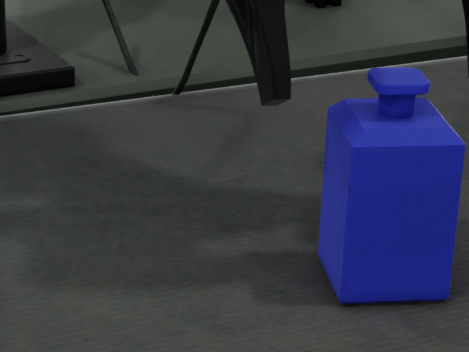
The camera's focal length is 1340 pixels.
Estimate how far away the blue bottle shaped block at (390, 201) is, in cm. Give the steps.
Physical span ≈ 9.5 cm
Edges: (384, 303), (400, 67)
Span in the image = √((400 − 384)² + (303 − 67)²) = 237 px
Distance from the camera = focal length × physical span / span in the image = 1340 × 9.5 / 237 = 53.7 cm
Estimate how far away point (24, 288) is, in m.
0.548
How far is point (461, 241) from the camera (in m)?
0.605
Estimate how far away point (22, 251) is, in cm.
57.9
